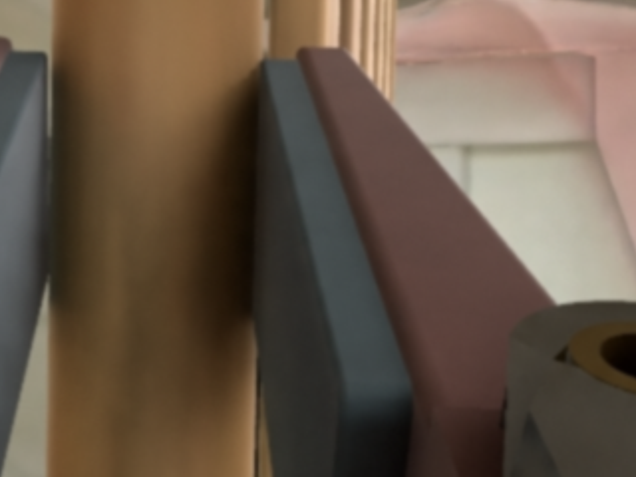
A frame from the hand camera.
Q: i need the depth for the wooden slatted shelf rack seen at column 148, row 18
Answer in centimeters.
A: 10 cm.
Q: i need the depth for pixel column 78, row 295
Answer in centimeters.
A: 10 cm.
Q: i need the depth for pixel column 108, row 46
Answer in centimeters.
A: 10 cm.
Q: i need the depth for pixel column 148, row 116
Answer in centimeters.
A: 10 cm.
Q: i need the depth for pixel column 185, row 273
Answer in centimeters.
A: 10 cm.
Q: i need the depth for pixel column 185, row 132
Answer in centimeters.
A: 10 cm.
